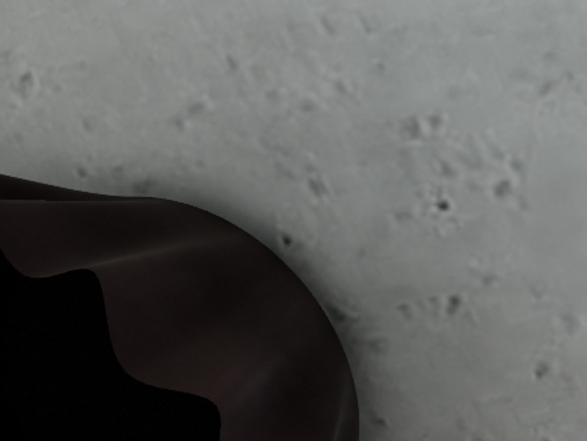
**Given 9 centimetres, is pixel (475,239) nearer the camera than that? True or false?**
false

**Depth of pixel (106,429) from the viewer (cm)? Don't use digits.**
fourteen centimetres

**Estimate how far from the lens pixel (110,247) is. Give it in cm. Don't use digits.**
nine centimetres

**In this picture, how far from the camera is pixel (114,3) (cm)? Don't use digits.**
thirteen centimetres

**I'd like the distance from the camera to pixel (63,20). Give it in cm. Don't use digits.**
thirteen centimetres

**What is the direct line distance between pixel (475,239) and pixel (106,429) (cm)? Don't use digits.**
nine centimetres

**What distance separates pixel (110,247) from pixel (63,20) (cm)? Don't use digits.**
seven centimetres

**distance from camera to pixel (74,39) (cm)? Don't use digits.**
thirteen centimetres

